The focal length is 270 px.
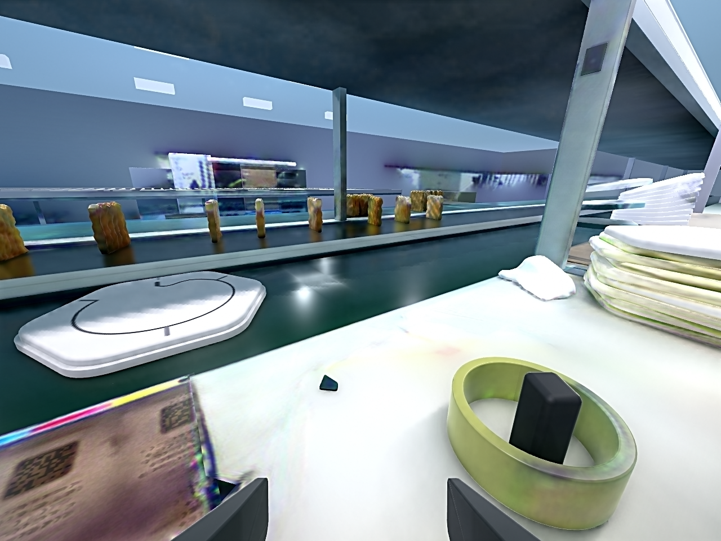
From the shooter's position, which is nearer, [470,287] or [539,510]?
[539,510]

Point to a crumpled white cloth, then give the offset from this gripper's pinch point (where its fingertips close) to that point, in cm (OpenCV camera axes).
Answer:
(535, 277), offset (27.2, -5.0, 35.1)

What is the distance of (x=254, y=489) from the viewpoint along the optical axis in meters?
0.064

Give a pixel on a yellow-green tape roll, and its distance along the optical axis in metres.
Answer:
(612, 451), 0.143 metres

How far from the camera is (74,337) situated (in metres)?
0.275

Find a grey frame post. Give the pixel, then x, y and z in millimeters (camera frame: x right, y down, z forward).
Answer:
[604, 37], at (376, -359, 422)

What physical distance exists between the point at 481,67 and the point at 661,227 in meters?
0.670

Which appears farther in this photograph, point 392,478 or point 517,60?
point 517,60

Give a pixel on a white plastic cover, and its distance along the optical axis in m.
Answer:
[644, 270], 0.327 m

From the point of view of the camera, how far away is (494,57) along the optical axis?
2.462 feet

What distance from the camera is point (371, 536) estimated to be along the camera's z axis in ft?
0.412

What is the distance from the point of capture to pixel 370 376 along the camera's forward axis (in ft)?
0.753

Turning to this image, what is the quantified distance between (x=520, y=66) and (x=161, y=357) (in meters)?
1.092

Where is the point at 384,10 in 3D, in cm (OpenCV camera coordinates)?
(4.8, -52.3, 55.3)

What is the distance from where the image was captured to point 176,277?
449 millimetres

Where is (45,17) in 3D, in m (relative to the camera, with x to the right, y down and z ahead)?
(-0.681, -0.546, 0.592)

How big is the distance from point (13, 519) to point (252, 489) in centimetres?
16.9

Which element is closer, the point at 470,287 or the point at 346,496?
the point at 346,496

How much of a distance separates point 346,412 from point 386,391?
0.037m

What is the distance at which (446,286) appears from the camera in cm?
47.5

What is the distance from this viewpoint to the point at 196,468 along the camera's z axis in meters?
0.154
